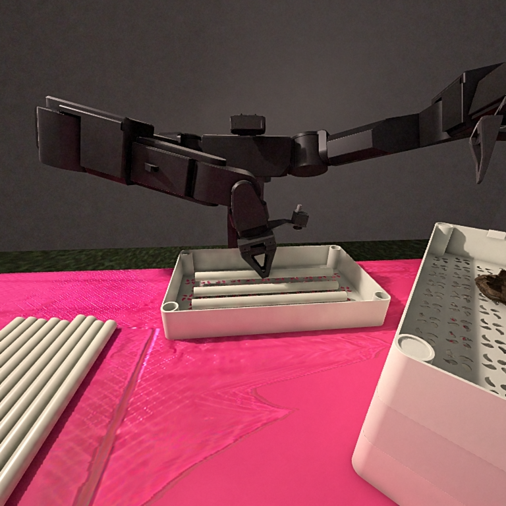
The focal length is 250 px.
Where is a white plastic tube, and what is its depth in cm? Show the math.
Location: (215, 275)
Edge pixels: (195, 276), (258, 274)
Span in pixels = sqrt((258 - 195)^2 + (276 - 274)^2) = 63 px
True span: about 12.5 cm
Distance from the camera = focal length * true span / span in pixels = 250 * 12.5 / 63 = 49.6 cm
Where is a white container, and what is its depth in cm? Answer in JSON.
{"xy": [482, 416], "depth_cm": 15.0}
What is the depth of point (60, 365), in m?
0.325
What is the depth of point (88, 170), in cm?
43.1
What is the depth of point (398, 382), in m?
0.177
